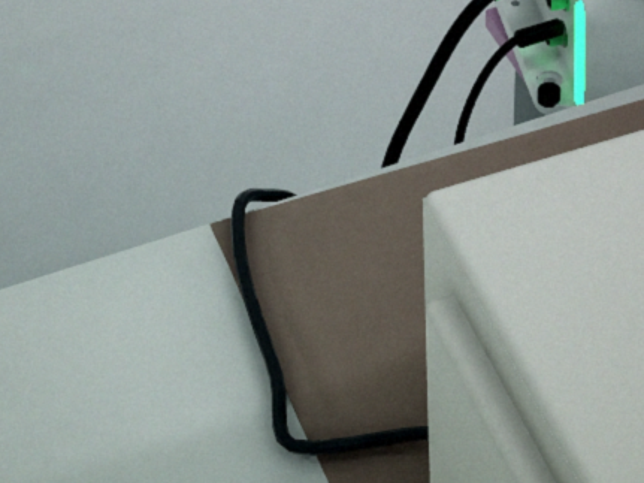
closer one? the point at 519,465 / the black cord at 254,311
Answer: point at 519,465
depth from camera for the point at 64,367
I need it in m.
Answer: 0.979
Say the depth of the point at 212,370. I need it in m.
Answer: 0.972
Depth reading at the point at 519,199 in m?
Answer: 0.761
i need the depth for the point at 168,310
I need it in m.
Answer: 1.001
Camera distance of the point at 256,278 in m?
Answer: 1.010
